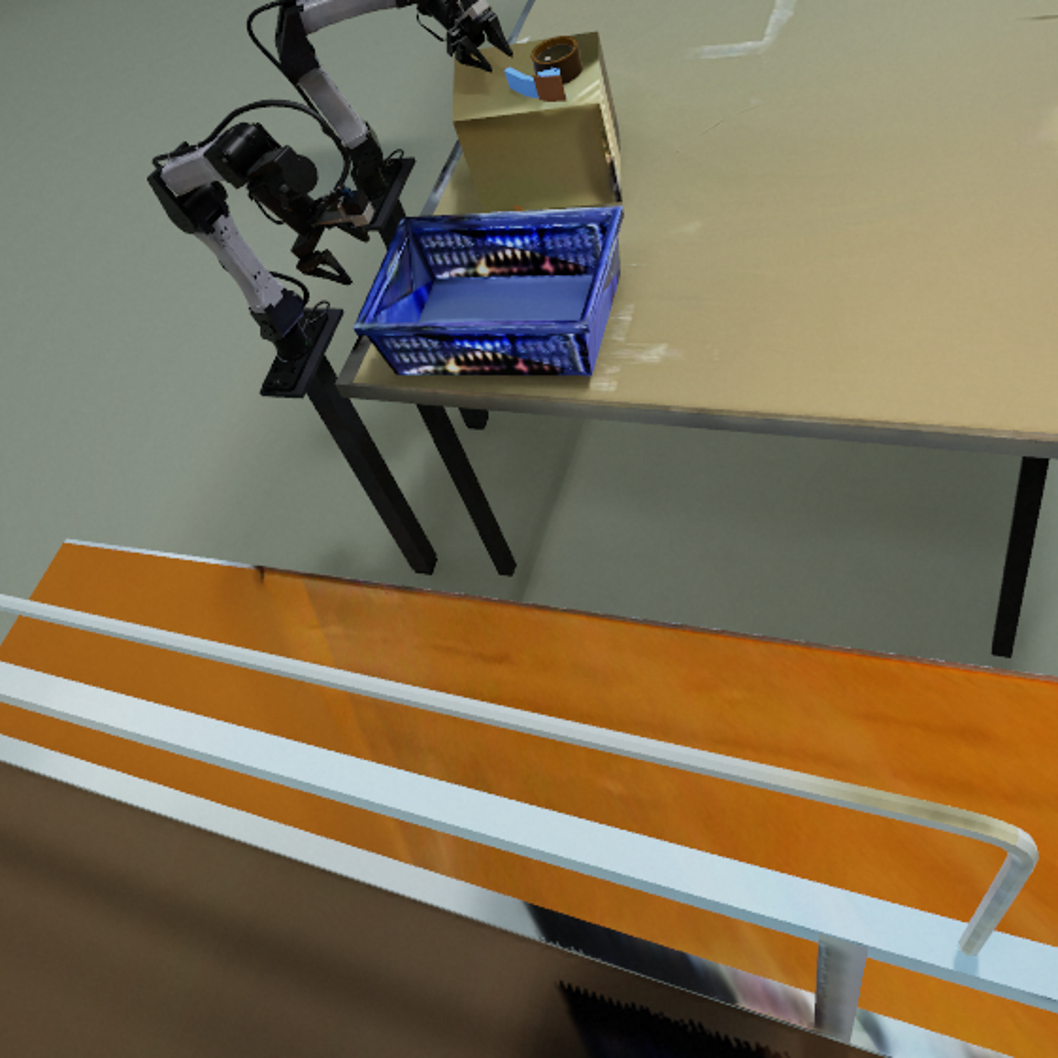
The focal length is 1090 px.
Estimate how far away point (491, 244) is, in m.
2.02
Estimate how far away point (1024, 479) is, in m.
1.70
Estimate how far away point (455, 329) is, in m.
1.83
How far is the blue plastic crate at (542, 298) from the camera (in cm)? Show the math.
True span: about 43.6 cm
Edges: (370, 290), (616, 290)
Span in pixels = 616 - 370 = 246 px
Distance from the camera = focal length * true span / span in pixels = 1090 * 43.6 / 246 = 193.2 cm
